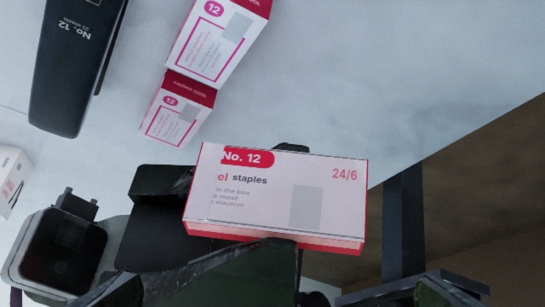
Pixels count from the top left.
Query: In this picture, how far from the camera is the black stapler at (89, 31) in millimeters? Return JSON.
Result: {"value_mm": 223}
Query: In this picture, how far from the camera is the staple box at (271, 198) in millimeters? Return JSON.
Result: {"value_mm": 173}
Query: In this picture, how far from the camera is the spot at (73, 242) in millimeters? Return JSON.
Result: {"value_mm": 265}
